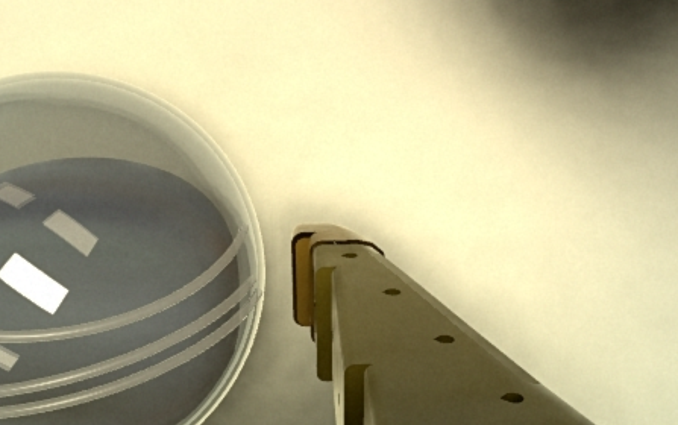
The capsule ball at <81, 245> has a depth from the camera of eight centimetres.
In this image, the depth of pixel <633, 75> is roughly twelve centimetres.
Along the camera's viewing axis, pixel <466, 182> is thirteen centimetres out.
Between pixel <346, 214> and pixel <354, 343>, the nearer to the camera turns out to be pixel <354, 343>.
Of pixel <469, 17> and pixel <354, 242>, the one nearer the lens is pixel <354, 242>.
From where the picture was taken, pixel <677, 267> is about thirteen centimetres away.
